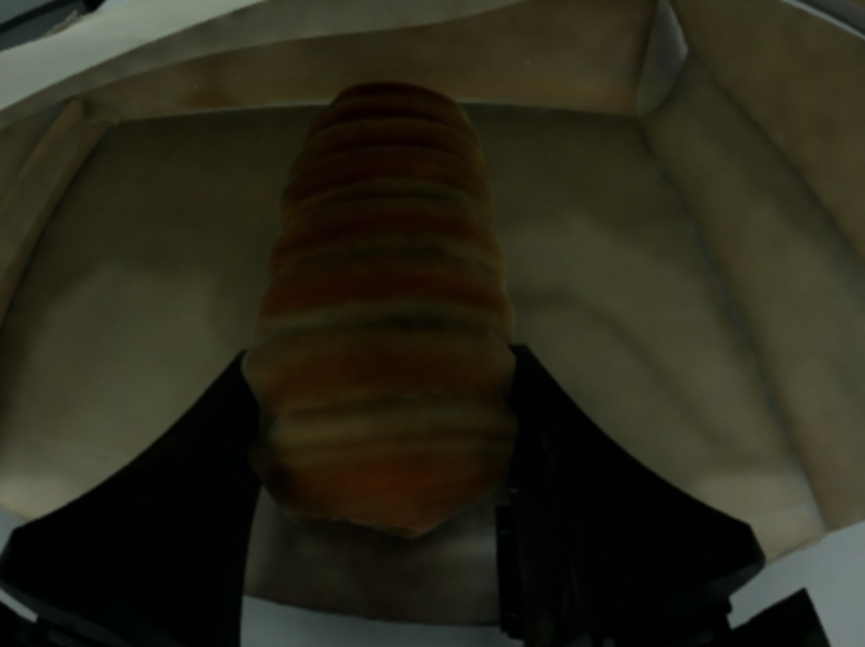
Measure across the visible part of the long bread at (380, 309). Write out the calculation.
True size ≈ 5.8 cm
Endpoints: (256, 312), (513, 307)
Size in the image = √((513 - 256)² + (312 - 307)²) = 257 px
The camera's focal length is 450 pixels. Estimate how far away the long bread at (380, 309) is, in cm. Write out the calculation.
Depth = focal length · true size / size in the image = 450 · 5.8 / 257 = 10.2 cm
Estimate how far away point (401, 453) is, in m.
0.07
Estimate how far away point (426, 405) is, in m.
0.08
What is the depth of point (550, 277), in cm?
14.7
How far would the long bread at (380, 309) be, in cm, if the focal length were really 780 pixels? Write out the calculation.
Depth = focal length · true size / size in the image = 780 · 5.8 / 257 = 17.6 cm
